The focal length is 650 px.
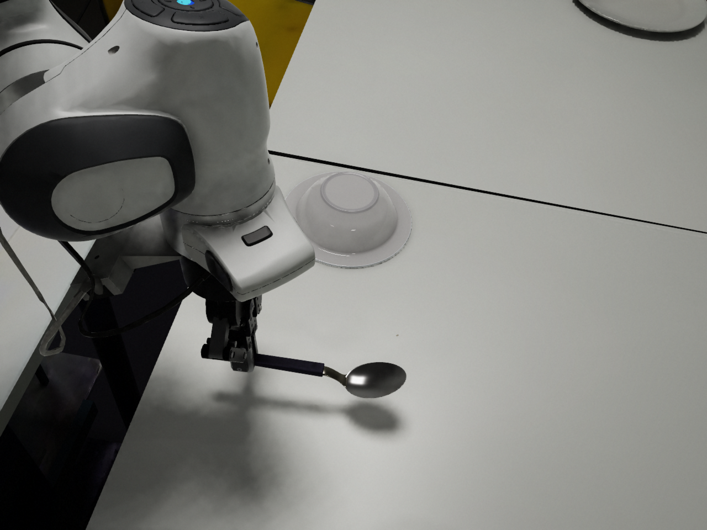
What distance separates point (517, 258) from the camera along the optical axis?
2.673 ft

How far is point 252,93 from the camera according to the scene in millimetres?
404

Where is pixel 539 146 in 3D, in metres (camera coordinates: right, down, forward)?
(0.274, -0.175, 0.961)

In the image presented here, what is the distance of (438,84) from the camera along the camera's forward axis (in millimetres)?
1037

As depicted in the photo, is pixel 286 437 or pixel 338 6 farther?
pixel 338 6

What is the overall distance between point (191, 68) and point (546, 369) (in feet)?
1.675

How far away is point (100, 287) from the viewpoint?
1.546ft

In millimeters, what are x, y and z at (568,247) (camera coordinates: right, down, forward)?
(275, -22, 834)

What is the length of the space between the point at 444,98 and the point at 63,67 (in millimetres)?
727

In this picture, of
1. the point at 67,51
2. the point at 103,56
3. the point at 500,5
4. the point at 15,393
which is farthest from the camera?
the point at 500,5

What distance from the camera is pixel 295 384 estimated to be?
2.210 feet

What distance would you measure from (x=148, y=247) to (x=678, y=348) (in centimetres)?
59.7

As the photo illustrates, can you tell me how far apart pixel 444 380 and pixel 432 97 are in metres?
0.498

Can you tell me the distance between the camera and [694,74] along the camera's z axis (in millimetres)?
1129

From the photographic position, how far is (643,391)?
0.707 m

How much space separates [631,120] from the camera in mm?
1025

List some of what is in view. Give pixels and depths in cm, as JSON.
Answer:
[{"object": "white bowl", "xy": [358, 234], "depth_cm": 77.9}, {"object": "spoon", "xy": [359, 381], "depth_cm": 63.8}]

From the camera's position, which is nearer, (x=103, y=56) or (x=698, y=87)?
(x=103, y=56)
